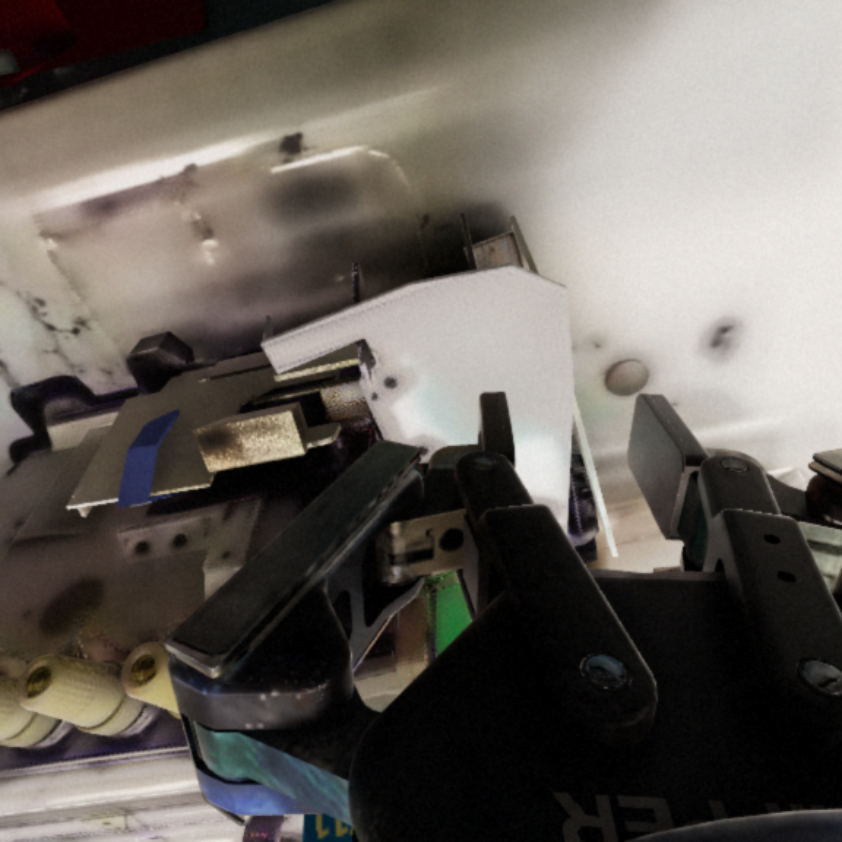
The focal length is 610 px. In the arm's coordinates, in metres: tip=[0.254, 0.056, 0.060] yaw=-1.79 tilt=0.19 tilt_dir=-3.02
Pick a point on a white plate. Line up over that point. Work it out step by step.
White plate: pixel (430, 396)
Spot straight below the gripper: (522, 293)
Gap right in the image ≈ -0.037 m
Gap up in the image ≈ -0.047 m
Image right, in the arm's axes = (cos(yaw), sin(yaw)) = (cos(-1.79), sin(-1.79)) = (-0.217, -0.976)
Image up, in the arm's axes = (-sin(yaw), cos(yaw)) = (0.976, -0.217)
Move = gap right × image right + gap up × image up = -0.037 × (-0.217, -0.976) + (-0.047) × (0.976, -0.217) = (-0.038, 0.046) m
Target = tip + move = (0.254, 0.056) + (-0.038, 0.046) = (0.216, 0.102) m
Distance to move = √((-0.038)² + 0.046²) = 0.060 m
Lined up already (within 0.02 m)? 0.060 ≥ 0.02, so no
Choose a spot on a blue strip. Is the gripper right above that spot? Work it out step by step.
Blue strip: pixel (142, 483)
Spot straight below the gripper: (522, 293)
Gap right in the image ≈ -0.174 m
Gap up in the image ≈ -0.089 m
Image right, in the arm's axes = (cos(yaw), sin(yaw)) = (cos(-1.79), sin(-1.79)) = (-0.217, -0.976)
Image up, in the arm's axes = (-sin(yaw), cos(yaw)) = (0.976, -0.217)
Move = gap right × image right + gap up × image up = -0.174 × (-0.217, -0.976) + (-0.089) × (0.976, -0.217) = (-0.049, 0.189) m
Target = tip + move = (0.254, 0.056) + (-0.049, 0.189) = (0.205, 0.245) m
Distance to move = √((-0.049)² + 0.189²) = 0.195 m
Lined up (within 0.02 m)? 0.195 ≥ 0.02, so no
